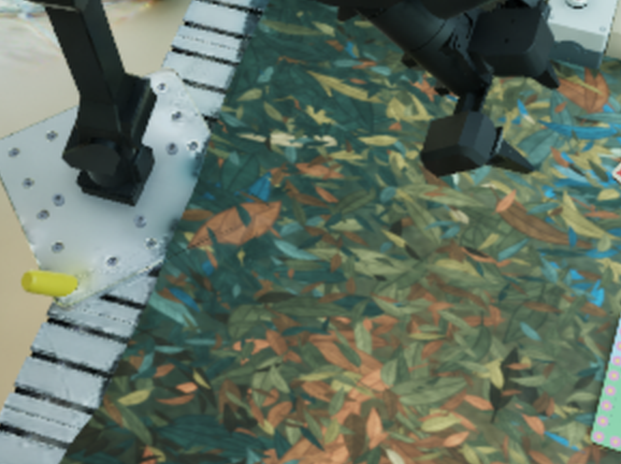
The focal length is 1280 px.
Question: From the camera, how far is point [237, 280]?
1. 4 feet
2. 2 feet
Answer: 1.

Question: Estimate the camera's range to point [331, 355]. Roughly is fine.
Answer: 4 feet

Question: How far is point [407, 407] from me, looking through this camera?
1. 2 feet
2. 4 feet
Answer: 2.

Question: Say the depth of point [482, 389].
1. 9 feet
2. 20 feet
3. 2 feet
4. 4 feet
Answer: 4.

